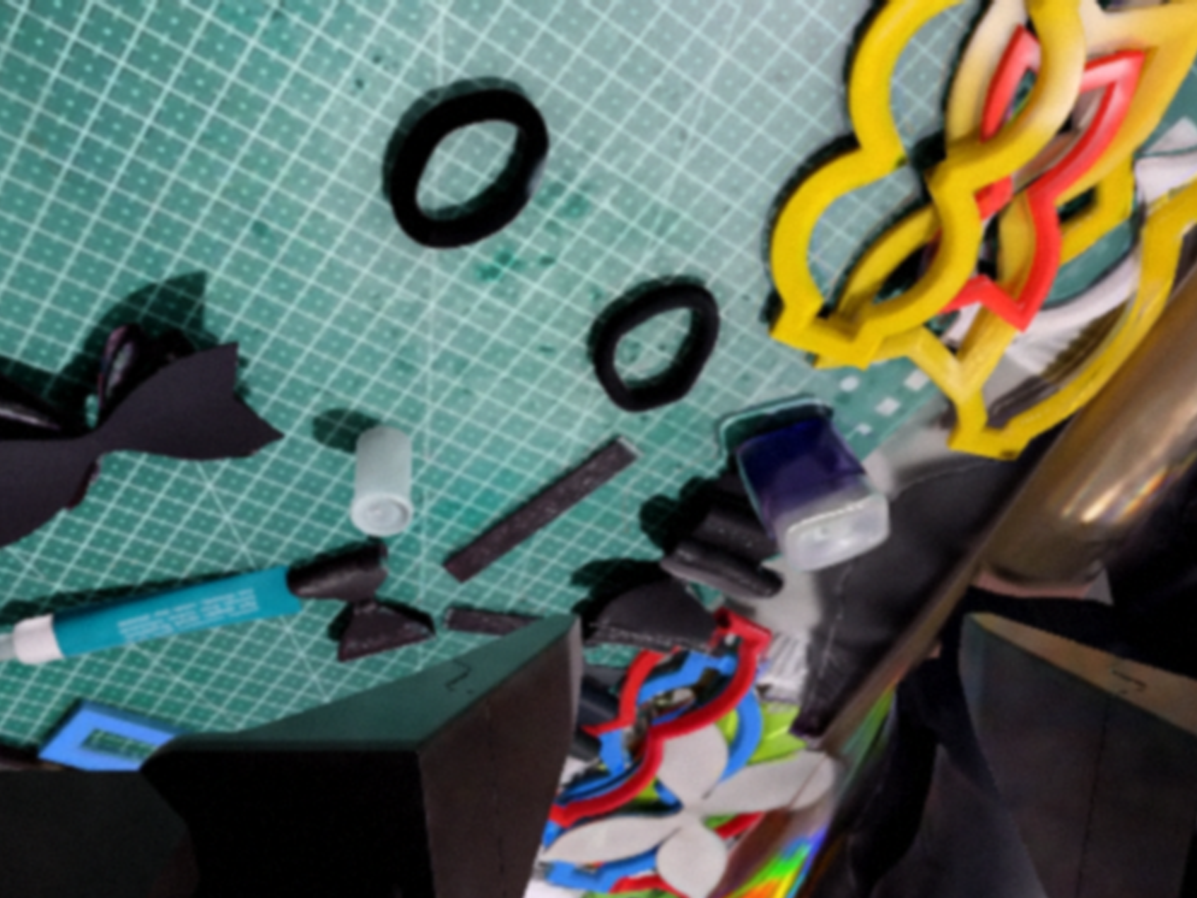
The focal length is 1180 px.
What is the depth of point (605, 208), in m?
0.312
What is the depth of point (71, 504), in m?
0.332
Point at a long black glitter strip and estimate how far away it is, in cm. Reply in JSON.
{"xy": [490, 552], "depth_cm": 39.2}
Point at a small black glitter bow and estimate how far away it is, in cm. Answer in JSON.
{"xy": [379, 634], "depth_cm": 40.2}
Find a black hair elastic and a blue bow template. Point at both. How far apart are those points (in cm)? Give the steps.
Black hair elastic: at (439, 237), depth ≈ 29.9 cm
Blue bow template: at (634, 863), depth ≈ 54.5 cm
Gap across the image ≈ 24.0 cm
Depth gap = 54.5 - 29.9 = 24.6 cm
Distance = sqrt(gap across the image^2 + depth gap^2) = sqrt(24.0^2 + 24.6^2) = 34.4 cm
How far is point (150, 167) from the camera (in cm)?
28.0
